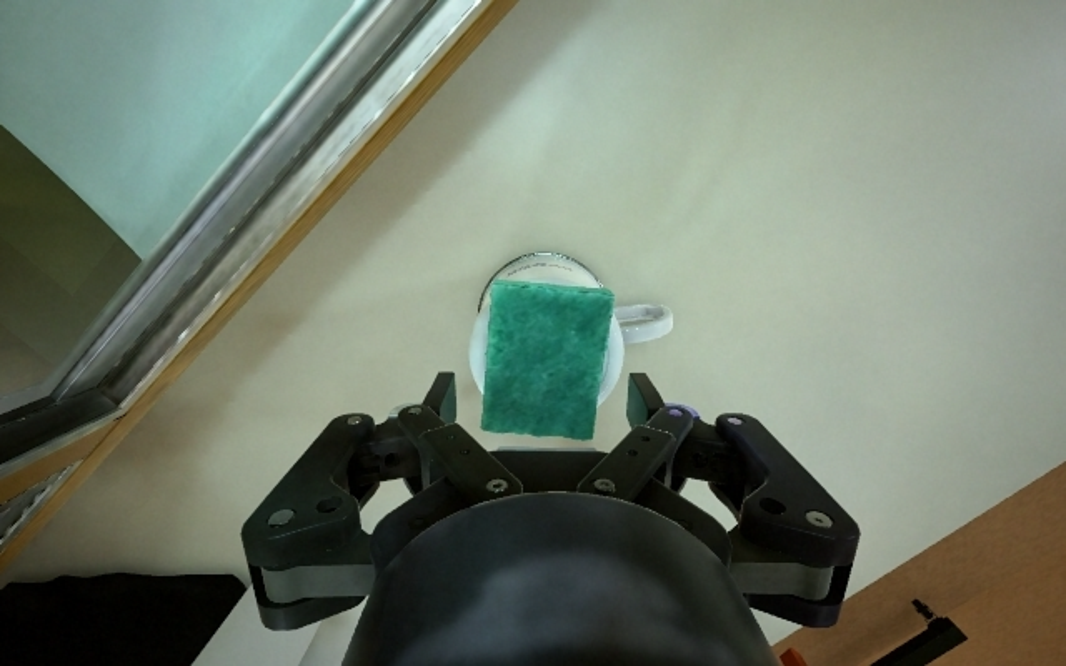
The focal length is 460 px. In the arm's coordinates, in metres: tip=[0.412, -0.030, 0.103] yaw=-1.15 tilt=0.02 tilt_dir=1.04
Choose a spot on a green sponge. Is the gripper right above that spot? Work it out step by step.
Green sponge: pixel (528, 337)
Where the gripper would land: (541, 371)
Gap right in the image: about -0.006 m
Gap up in the image: about 0.018 m
Image right, in the arm's axes = (cos(yaw), sin(yaw)) = (cos(-1.15), sin(-1.15)) = (0.408, -0.913)
Image up, in the arm's axes = (-sin(yaw), cos(yaw)) = (0.913, 0.408)
Move = gap right * image right + gap up * image up = -0.006 * (0.408, -0.913) + 0.018 * (0.913, 0.408) = (0.014, 0.013) m
Target = tip + move = (0.412, -0.030) + (0.014, 0.013) = (0.426, -0.017) m
Length of the move = sqrt(0.014^2 + 0.013^2) = 0.019 m
Lined up (within 0.02 m)? 0.019 < 0.02, so yes
